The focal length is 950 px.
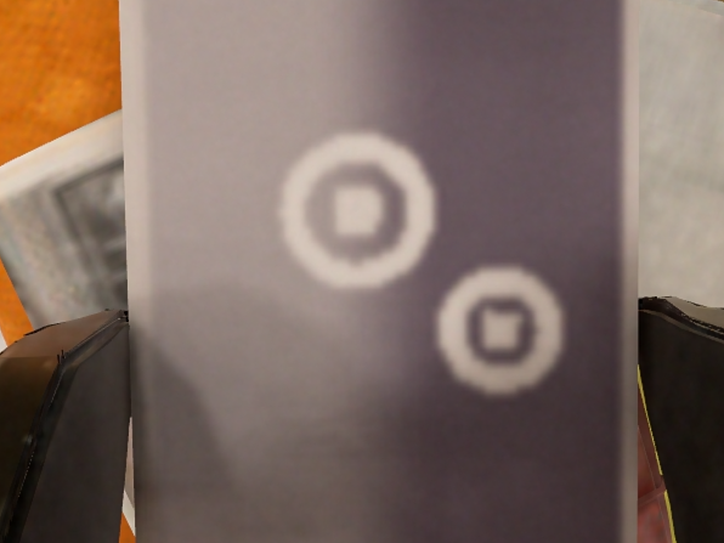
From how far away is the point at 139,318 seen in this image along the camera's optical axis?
0.330 feet

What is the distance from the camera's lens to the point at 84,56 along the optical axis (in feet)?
0.431

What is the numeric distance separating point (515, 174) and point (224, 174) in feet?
0.102

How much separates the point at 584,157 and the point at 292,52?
1.31 inches

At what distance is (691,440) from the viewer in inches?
3.65

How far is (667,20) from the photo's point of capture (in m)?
0.178

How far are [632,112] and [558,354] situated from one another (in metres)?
0.027

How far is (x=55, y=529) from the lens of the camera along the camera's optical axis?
0.070m

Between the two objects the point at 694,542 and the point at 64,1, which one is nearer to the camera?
the point at 694,542

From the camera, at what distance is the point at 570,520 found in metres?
0.106

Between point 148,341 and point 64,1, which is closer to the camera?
point 148,341

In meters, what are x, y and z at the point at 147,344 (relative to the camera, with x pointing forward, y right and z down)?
(0.101, -0.023, 0.008)

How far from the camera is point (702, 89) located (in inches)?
7.05

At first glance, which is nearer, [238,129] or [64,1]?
[238,129]

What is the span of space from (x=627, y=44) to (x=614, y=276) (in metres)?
0.025

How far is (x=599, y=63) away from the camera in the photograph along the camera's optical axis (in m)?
0.102

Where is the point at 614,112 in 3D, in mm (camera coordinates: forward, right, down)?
(103, 27, -17)
